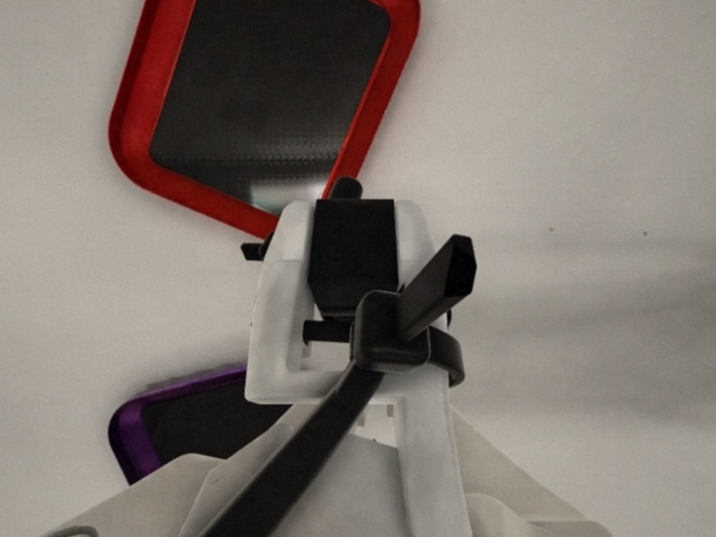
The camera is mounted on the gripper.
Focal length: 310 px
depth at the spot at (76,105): 11.9cm.
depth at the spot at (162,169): 12.3cm.
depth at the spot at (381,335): 2.4cm.
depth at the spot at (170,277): 13.5cm.
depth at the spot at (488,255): 13.4cm.
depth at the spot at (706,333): 14.3cm.
